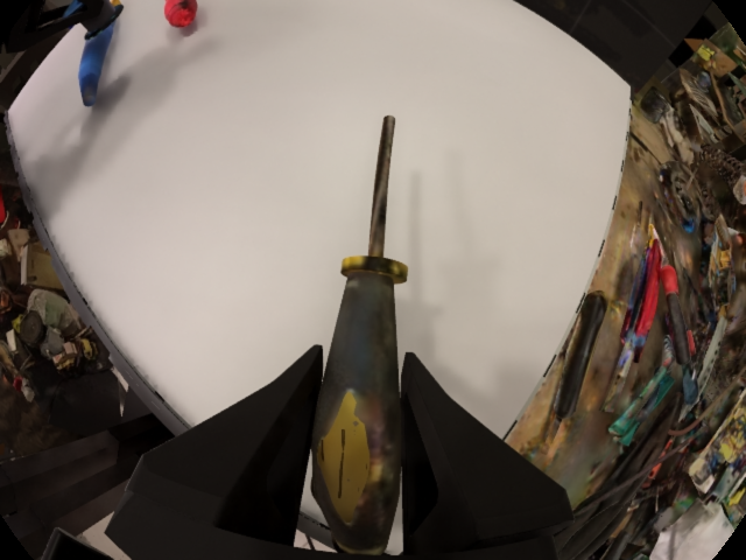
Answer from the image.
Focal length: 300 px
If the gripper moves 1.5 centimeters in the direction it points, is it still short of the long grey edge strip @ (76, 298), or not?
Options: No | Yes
Yes

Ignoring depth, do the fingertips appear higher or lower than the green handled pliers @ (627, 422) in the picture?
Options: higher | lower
higher

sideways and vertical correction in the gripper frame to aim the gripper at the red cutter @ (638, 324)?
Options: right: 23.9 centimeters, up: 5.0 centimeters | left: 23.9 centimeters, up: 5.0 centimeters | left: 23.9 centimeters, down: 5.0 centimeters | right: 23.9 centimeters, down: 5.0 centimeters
right: 23.9 centimeters, down: 5.0 centimeters

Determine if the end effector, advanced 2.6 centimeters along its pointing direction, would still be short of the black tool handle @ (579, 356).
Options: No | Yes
Yes

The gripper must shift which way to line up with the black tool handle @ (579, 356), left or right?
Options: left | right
right

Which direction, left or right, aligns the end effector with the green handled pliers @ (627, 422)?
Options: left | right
right

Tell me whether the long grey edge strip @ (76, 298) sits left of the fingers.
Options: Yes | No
Yes

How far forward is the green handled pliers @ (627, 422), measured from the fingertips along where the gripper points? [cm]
2.3 centimeters

